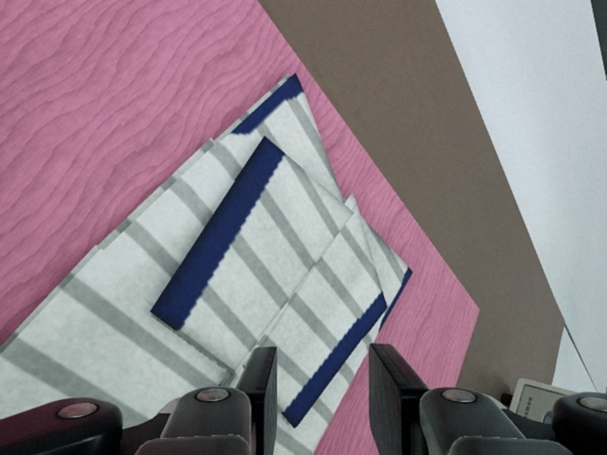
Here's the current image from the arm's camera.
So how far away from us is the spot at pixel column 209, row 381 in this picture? about 189 mm
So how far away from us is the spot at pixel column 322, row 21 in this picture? about 382 mm
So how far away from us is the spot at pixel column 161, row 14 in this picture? about 180 mm
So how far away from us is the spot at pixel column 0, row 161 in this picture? about 143 mm
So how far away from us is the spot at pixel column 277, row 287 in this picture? about 210 mm
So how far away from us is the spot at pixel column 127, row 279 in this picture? about 164 mm
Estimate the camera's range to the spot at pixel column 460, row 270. about 569 mm
